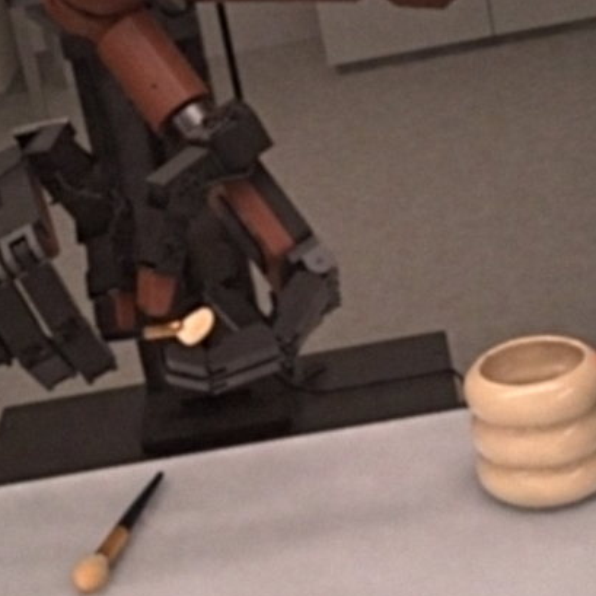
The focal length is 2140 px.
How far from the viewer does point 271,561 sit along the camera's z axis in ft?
5.201

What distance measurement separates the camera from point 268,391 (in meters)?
2.400

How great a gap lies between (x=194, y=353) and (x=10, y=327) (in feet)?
0.442

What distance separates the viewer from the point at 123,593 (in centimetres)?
158.1

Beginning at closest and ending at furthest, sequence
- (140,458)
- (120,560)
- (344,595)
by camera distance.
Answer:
(344,595) → (120,560) → (140,458)

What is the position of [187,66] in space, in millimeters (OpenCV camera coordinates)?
(-84, -176, 1622)

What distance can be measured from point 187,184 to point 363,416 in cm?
87.4

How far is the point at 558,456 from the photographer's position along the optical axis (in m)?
1.558

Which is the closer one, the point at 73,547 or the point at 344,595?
the point at 344,595

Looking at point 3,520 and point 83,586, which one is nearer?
point 83,586

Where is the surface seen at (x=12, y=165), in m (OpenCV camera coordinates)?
(-0.207, -0.096, 1.544)

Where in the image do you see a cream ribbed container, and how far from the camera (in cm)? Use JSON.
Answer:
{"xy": [550, 429], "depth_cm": 155.5}

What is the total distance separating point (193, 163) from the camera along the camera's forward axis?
4.907 feet

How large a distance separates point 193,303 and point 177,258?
0.826 m

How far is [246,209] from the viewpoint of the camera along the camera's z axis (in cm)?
153.5

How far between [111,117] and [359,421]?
42.3 cm

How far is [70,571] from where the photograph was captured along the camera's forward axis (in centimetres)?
162.9

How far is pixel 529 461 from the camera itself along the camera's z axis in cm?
156.1
